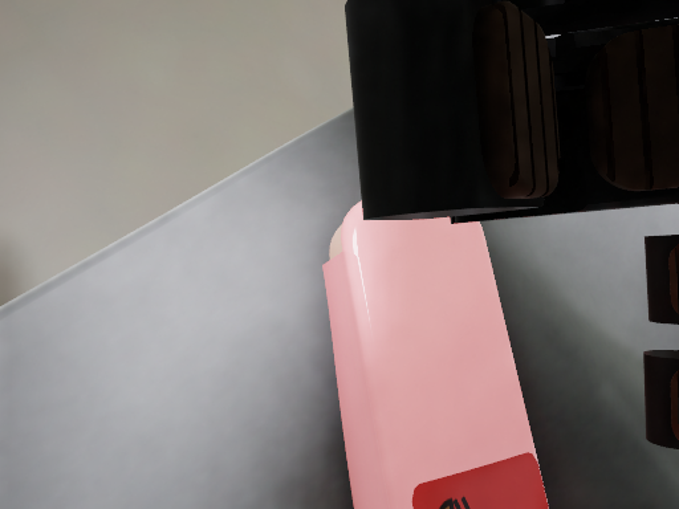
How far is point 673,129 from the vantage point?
61mm

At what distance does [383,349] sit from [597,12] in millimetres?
79

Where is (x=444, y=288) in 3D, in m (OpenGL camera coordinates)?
(0.025, -0.008, -0.134)

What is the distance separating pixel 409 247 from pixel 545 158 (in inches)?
3.09

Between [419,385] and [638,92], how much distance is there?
0.081 meters

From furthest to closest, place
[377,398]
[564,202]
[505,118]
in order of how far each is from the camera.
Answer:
[377,398]
[564,202]
[505,118]

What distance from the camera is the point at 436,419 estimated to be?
124 millimetres

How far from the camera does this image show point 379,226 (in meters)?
0.132

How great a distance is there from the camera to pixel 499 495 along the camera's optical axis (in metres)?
0.125

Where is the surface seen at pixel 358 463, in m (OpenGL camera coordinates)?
(0.005, -0.049, -0.131)

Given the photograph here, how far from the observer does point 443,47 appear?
46 mm

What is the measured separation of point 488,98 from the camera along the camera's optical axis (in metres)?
0.047

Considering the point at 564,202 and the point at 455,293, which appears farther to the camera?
the point at 455,293

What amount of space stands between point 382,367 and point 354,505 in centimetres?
3.8

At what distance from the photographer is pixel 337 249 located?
0.451 feet

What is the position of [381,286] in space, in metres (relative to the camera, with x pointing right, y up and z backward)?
(0.010, -0.007, -0.128)

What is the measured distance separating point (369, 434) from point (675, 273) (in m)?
0.074

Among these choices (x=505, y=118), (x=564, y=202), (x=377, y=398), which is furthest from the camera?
(x=377, y=398)

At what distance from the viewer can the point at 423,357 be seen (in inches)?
5.01

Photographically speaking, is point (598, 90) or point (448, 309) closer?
point (598, 90)

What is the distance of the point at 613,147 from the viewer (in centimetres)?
6.2

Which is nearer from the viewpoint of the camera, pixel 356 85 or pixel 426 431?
pixel 356 85
